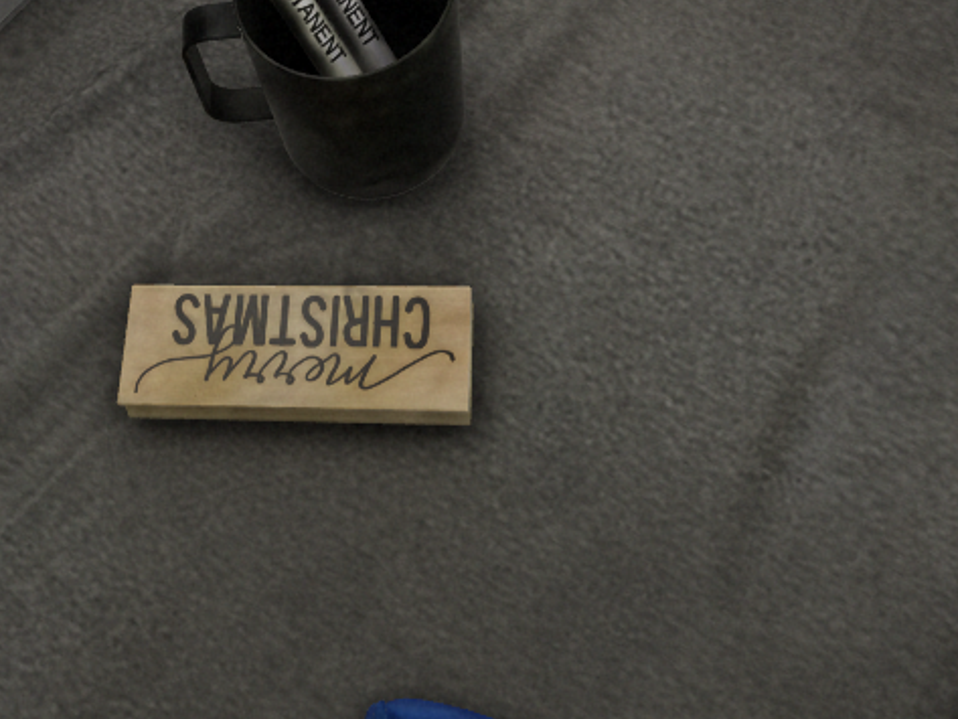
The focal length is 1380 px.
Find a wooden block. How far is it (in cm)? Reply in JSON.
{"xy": [207, 375], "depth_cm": 53.3}
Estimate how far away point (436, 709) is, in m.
0.49
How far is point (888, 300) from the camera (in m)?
0.53
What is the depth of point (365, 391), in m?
0.52
